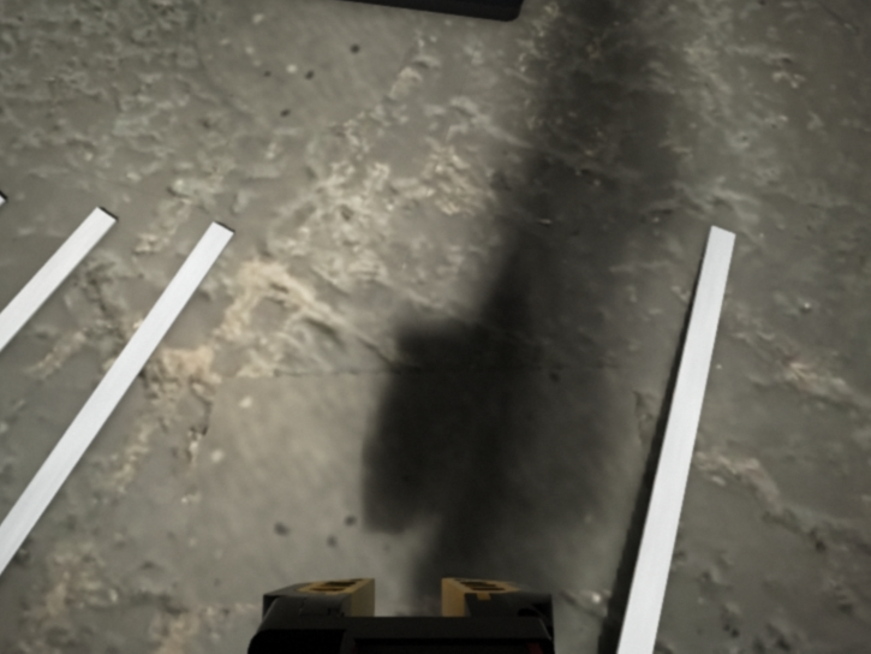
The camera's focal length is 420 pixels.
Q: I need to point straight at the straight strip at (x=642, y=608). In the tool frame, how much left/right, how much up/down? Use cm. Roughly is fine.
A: Right: 10 cm and down: 1 cm.
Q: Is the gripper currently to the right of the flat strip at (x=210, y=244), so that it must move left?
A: Yes.
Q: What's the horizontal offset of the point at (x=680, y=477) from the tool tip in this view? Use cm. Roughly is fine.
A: Right: 13 cm.
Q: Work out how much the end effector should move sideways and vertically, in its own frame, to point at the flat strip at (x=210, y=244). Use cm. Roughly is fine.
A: Left: 11 cm and up: 16 cm.
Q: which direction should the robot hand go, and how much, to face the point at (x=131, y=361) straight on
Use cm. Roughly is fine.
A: Left: 15 cm and up: 10 cm.
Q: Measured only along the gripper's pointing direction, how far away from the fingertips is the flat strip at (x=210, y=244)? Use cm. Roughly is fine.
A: 4 cm.
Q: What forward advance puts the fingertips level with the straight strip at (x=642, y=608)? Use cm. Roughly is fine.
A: 1 cm.
